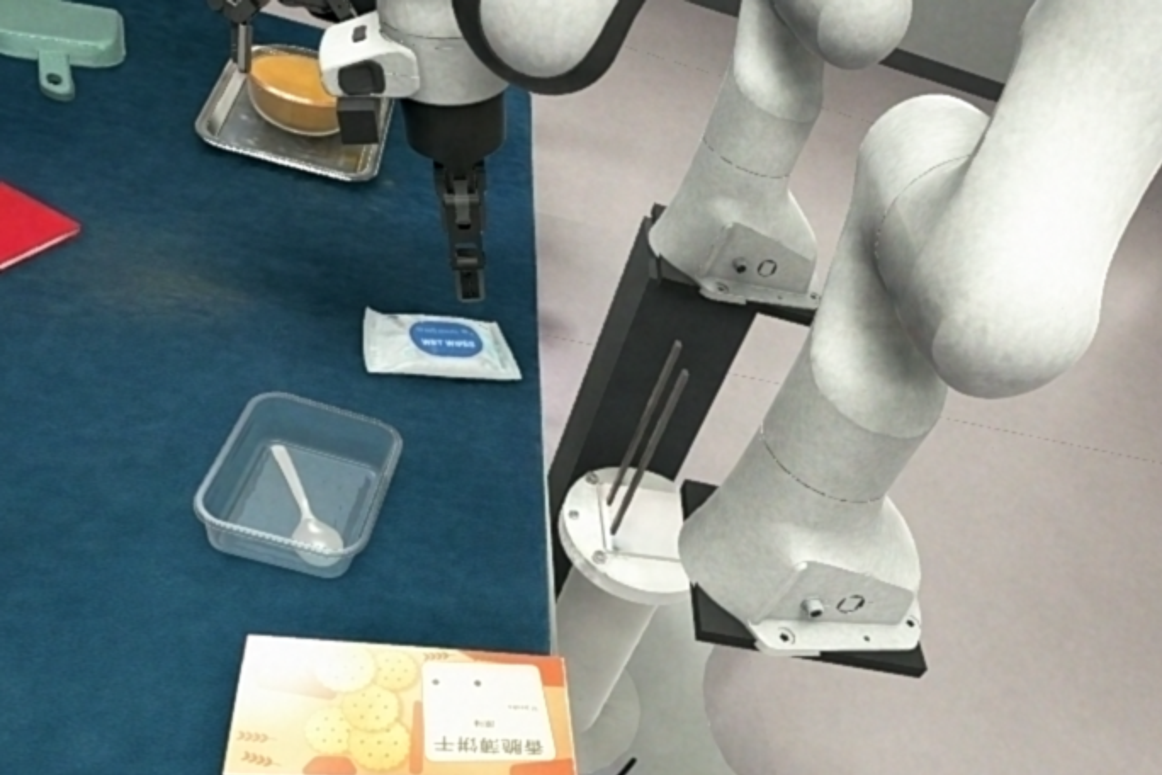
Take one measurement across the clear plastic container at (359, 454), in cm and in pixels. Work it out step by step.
True span ~ 11.7 cm
Edge pixels: (215, 457), (378, 511)
Span in the image = sqrt((378 - 215)**2 + (511 - 457)**2) = 172 px
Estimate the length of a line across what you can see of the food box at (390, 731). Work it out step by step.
True span ~ 19.7 cm
Edge pixels: (231, 726), (572, 738)
Span in the image = sqrt((572 - 231)**2 + (738 - 726)**2) = 341 px
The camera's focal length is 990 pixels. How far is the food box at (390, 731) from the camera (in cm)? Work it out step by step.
Depth = focal length * true span / span in the image = 990 * 19.7 / 341 = 57.2 cm
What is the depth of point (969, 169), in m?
0.55
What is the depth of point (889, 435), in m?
0.68
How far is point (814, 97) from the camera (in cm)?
104.5
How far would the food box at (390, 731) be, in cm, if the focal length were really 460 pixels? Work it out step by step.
Depth = focal length * true span / span in the image = 460 * 19.7 / 341 = 26.6 cm
